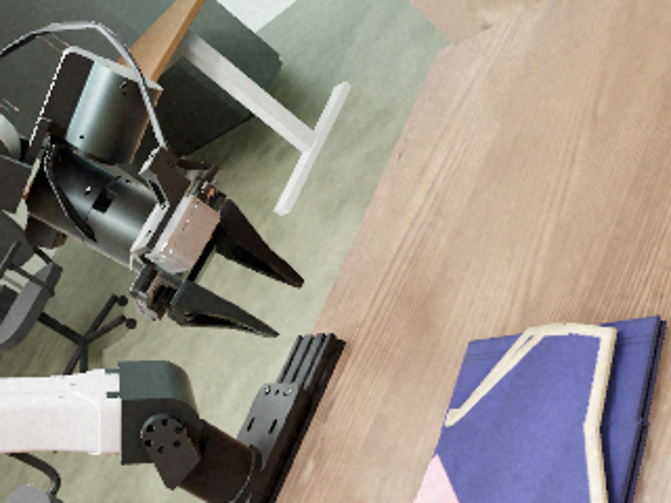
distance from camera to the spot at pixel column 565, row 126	0.695 meters
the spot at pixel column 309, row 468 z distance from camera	0.674 meters
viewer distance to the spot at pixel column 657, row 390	0.473 meters
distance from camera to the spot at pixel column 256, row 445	0.703 meters
